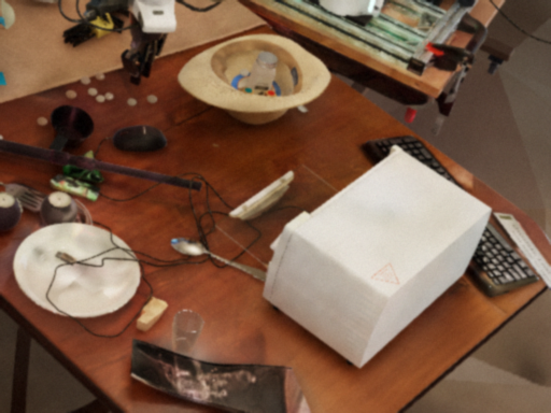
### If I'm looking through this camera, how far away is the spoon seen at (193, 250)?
I'd estimate 2.36 meters.

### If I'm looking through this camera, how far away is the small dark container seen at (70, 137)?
I'd estimate 2.53 meters.

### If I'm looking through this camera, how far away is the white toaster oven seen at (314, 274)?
I'd estimate 2.18 meters.

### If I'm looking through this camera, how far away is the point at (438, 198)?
I'd estimate 2.32 meters.

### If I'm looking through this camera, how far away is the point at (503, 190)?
I'd estimate 3.98 meters.

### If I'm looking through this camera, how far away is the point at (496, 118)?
I'd estimate 4.25 meters.

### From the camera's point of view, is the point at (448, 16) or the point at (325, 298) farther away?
The point at (448, 16) is more distant.

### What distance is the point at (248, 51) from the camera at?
Looks like 2.76 meters.

